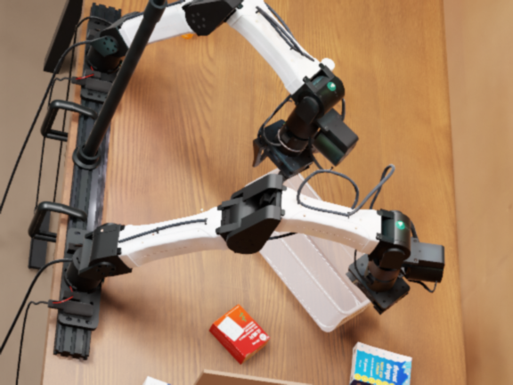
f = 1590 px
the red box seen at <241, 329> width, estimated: 0.09 m.
